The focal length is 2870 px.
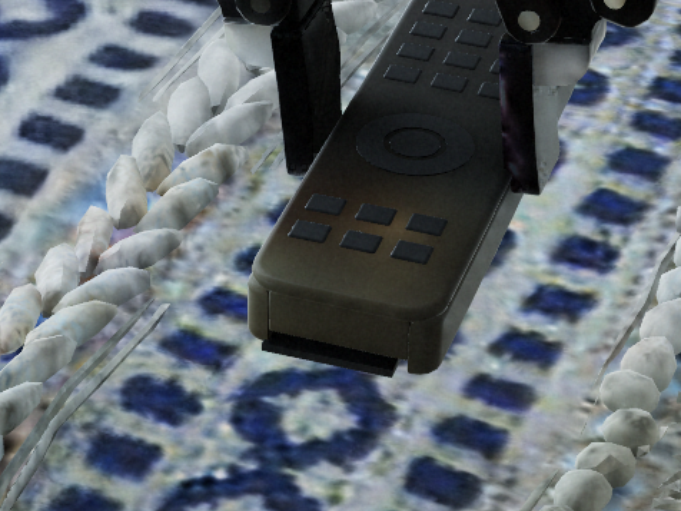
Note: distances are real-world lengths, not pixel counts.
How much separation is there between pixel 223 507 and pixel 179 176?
0.125m

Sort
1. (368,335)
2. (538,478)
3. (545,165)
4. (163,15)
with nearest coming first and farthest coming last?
1. (368,335)
2. (545,165)
3. (538,478)
4. (163,15)

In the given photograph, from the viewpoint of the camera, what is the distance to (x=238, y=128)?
76.8 centimetres

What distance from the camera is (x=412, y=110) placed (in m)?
0.639

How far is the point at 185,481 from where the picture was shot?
663 millimetres

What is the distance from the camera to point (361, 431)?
0.680 m

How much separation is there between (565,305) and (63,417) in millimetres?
137

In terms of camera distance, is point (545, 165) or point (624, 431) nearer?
point (545, 165)

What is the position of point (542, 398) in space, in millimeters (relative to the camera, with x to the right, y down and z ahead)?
(49, 35, 699)

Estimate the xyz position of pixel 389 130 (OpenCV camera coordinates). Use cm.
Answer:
(1.1, -2.7, 63.0)

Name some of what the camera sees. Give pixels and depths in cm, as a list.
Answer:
- remote control (372, 289): 57.9 cm

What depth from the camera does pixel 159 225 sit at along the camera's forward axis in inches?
29.03

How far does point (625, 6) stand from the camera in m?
0.588

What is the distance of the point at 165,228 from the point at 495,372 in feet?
0.314

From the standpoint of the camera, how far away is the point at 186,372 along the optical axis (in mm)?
694

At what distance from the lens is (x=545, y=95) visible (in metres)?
0.620

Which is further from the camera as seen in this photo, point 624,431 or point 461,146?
point 624,431
